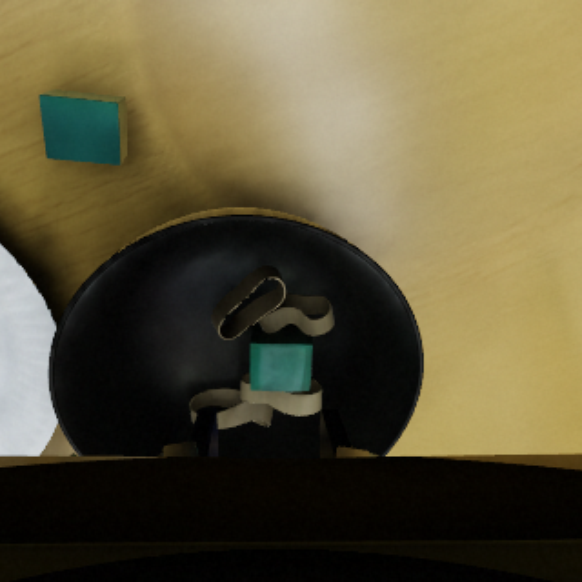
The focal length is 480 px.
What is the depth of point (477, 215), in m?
0.265
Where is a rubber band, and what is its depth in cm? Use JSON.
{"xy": [280, 317], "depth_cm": 26.0}
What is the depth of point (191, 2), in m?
0.208
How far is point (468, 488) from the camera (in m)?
0.017
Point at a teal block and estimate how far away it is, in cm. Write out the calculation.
Position in the image: (288, 371)
Edges: (249, 358), (312, 358)
Size in the image = 312 - 249 = 63 px
Physical size ≈ 3.5 cm
Depth = focal length * physical size / size in the image = 480 * 3.5 / 63 = 26.7 cm
